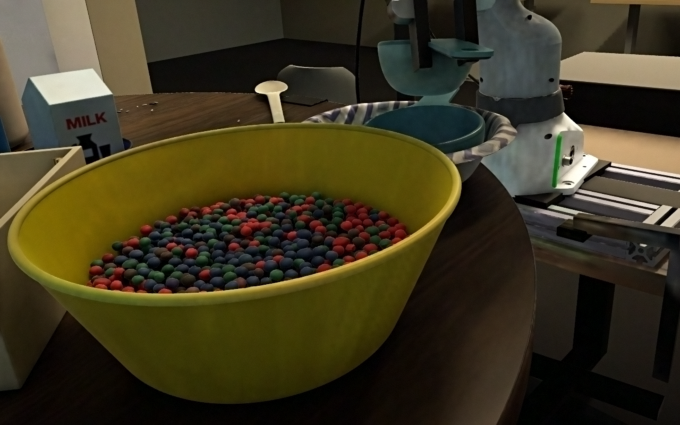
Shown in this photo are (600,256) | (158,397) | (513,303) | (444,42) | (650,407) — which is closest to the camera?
(158,397)

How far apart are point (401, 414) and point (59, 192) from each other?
17.2cm

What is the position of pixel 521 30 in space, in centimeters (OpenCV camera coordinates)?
(23.8, -23.9, 81.1)

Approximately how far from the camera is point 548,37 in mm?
818

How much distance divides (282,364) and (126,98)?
0.611 meters

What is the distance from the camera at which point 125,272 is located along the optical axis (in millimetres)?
259

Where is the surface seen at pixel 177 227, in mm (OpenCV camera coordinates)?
(-79, 7, 302)

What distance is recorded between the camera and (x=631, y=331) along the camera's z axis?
6.663ft

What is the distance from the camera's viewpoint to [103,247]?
28.2 cm

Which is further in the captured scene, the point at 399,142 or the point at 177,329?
the point at 399,142

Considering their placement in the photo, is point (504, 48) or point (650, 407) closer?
point (504, 48)

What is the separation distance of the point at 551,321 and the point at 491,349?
1998 mm

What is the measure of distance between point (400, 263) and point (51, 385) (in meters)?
0.153

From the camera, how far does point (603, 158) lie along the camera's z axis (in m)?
1.109

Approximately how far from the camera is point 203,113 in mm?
642

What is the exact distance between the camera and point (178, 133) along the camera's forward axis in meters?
0.578

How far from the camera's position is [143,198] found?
307 millimetres

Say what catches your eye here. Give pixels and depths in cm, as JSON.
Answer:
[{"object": "white spoon", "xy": [268, 88], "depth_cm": 70.3}]
